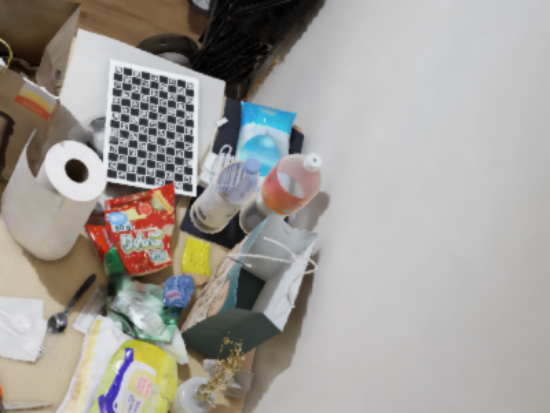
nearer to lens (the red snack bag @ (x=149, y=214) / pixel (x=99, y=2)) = The red snack bag @ (x=149, y=214).
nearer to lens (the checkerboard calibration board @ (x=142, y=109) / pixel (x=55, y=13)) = Pixel (x=55, y=13).
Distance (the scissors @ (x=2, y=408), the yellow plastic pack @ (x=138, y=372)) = 0.25 metres.
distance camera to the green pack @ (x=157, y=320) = 1.96 metres.
